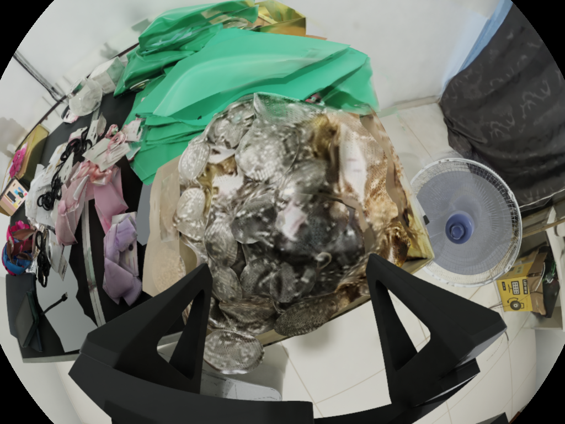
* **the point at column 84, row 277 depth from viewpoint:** 210mm.
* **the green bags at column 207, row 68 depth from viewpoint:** 202mm.
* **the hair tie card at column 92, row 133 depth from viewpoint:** 263mm.
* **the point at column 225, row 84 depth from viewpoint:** 150mm.
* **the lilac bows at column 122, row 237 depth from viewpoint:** 204mm.
